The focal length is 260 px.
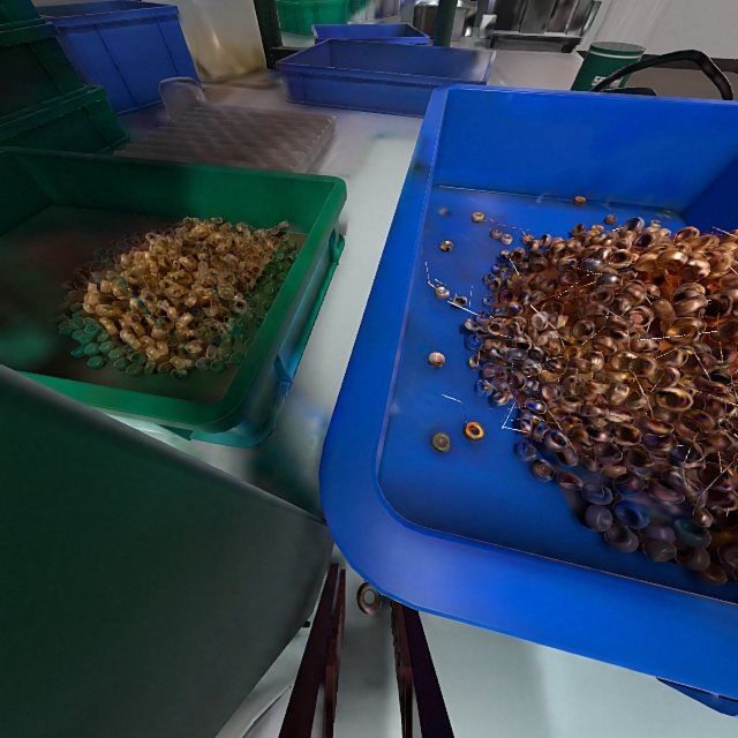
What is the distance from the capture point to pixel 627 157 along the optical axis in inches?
11.43

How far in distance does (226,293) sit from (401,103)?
0.56 meters

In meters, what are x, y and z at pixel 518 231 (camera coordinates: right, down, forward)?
(0.169, -0.156, 0.297)

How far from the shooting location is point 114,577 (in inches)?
0.77

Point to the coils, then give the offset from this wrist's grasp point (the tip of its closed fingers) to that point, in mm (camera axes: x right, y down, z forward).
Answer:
(141,303), offset (-184, -151, 96)

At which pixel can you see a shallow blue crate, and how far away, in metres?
(403, 92), 0.483 metres

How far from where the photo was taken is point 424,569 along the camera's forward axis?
60 millimetres

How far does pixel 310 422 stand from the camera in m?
0.18

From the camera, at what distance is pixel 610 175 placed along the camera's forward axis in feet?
1.00

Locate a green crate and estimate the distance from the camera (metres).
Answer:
(258,369), 0.134 metres

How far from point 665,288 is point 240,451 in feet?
0.95

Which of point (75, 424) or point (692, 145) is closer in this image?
point (75, 424)

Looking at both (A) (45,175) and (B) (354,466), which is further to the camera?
(A) (45,175)

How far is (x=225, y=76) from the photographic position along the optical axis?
0.64 m

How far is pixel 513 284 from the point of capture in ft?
0.72

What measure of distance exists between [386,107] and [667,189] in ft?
1.56

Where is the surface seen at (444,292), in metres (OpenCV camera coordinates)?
(0.068, -0.069, 0.237)

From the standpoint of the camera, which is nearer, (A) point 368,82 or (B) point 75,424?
(B) point 75,424

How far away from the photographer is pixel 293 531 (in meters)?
0.06

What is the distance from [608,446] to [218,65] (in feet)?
3.31
